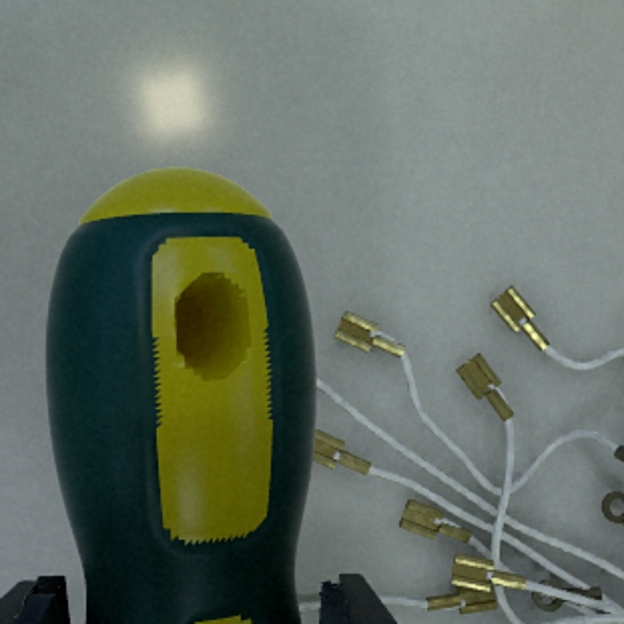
measured depth of the short white wire at pixel (432, 520): 18.0 cm.
nearer of point (141, 400) and point (446, 442): Point (141, 400).
point (233, 586) depth: 8.3 cm.
farther one between point (502, 580) and point (235, 386): Point (502, 580).
